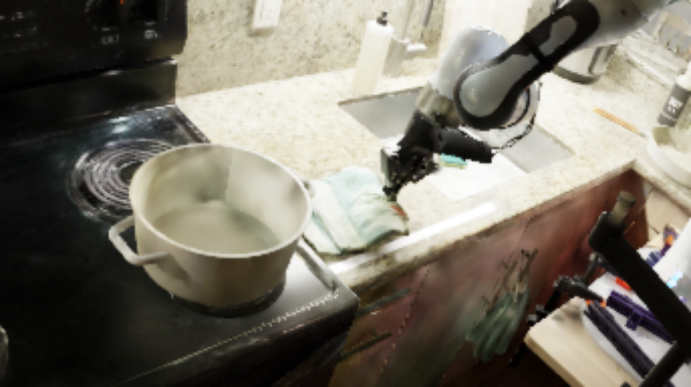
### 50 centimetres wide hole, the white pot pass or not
Yep.

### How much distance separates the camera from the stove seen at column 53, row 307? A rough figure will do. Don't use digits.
Eighty-one centimetres.

